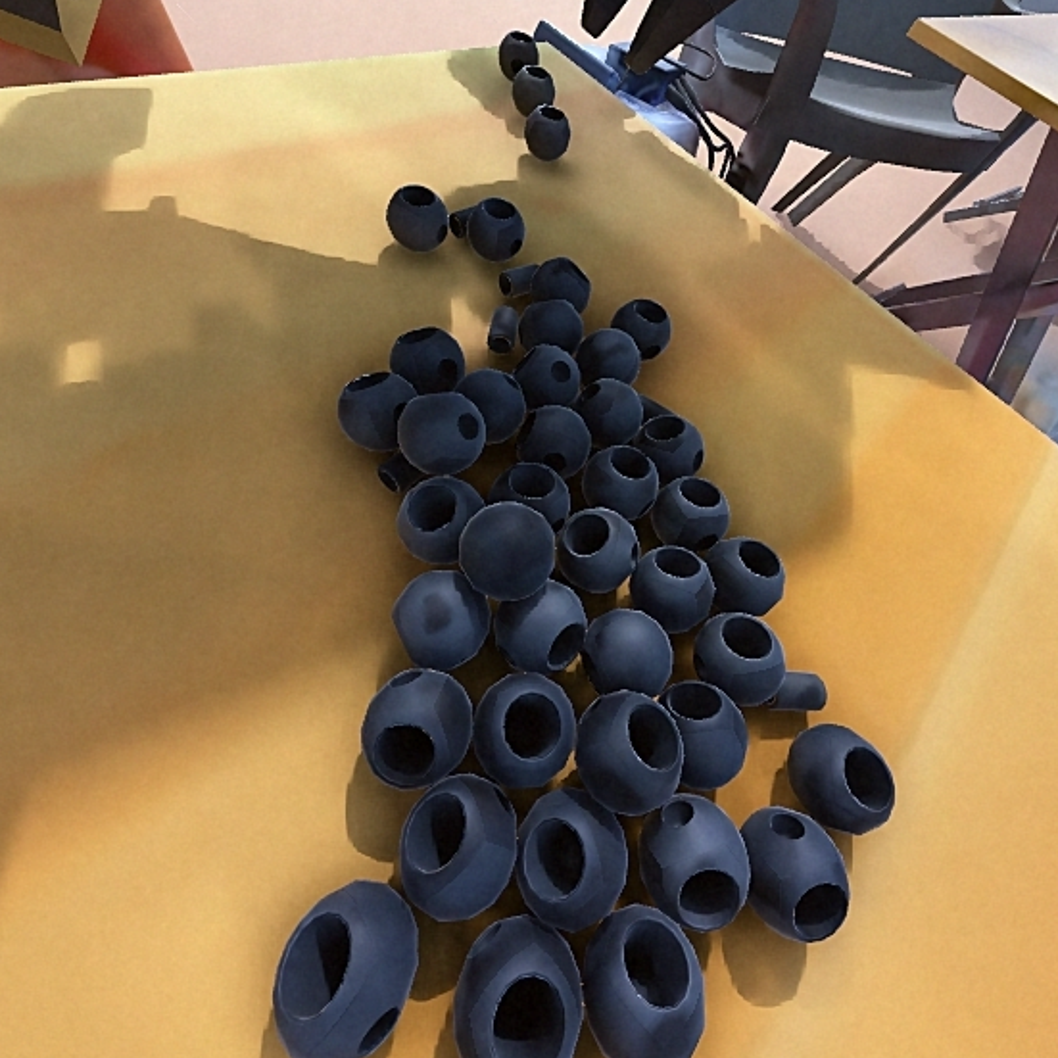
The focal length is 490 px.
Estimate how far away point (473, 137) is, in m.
0.19
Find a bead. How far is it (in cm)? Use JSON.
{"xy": [469, 817], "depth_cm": 7.1}
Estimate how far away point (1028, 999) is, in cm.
9.1
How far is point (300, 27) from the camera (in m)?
1.17
